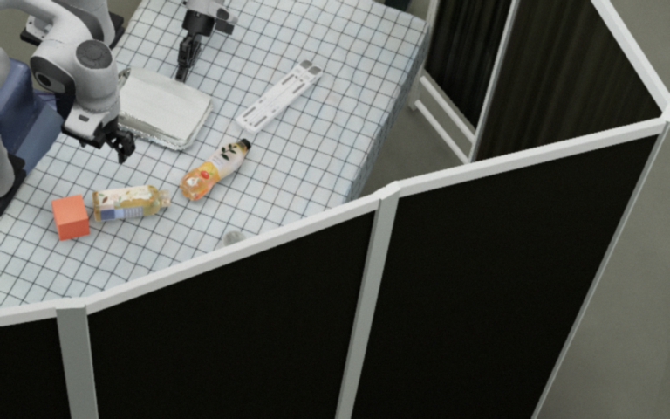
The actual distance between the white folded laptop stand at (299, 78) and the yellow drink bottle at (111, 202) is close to 0.62 metres.
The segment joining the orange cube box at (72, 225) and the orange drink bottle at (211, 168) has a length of 0.36 metres.
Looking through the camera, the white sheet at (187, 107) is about 3.65 metres away.
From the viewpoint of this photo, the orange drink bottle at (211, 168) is 3.50 metres away.
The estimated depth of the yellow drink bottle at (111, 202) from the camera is 3.42 metres.
